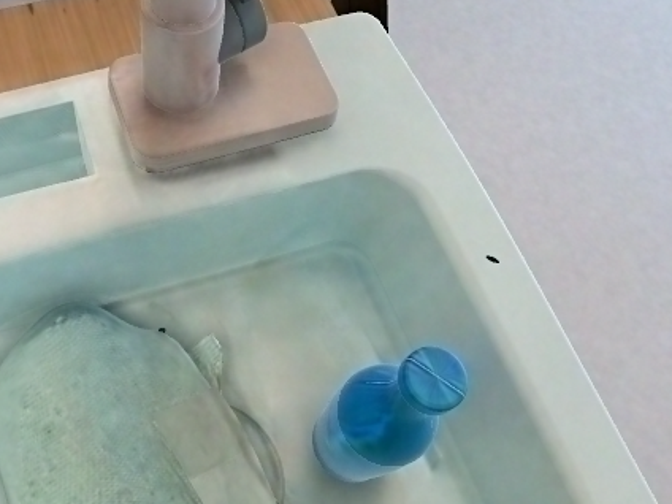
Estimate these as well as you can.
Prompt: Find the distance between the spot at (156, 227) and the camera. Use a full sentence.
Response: In this image, the depth of the spot at (156, 227) is roughly 23.9 centimeters.

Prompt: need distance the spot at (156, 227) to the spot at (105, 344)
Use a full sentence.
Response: The distance separating the spot at (156, 227) and the spot at (105, 344) is roughly 5.4 centimeters.

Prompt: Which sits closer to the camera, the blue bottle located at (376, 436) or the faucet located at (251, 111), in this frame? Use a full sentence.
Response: Looking at the blue bottle located at (376, 436) and the faucet located at (251, 111), what sits nearer the lens is the blue bottle.

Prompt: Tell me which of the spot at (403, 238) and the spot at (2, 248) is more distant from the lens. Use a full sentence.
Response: Measured from the camera, the farther of the spot at (403, 238) and the spot at (2, 248) is the spot at (403, 238).

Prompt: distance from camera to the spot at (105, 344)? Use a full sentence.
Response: The z-distance from the camera to the spot at (105, 344) is 25.7 centimeters.

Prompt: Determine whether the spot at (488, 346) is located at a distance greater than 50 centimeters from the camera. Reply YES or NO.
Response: NO

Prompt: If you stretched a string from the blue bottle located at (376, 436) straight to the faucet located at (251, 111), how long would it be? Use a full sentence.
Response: A straight line from the blue bottle located at (376, 436) to the faucet located at (251, 111) would be 12.3 centimeters long.

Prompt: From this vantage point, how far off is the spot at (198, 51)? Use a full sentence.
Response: Seen from the camera, the spot at (198, 51) lies at a depth of 21.9 centimeters.

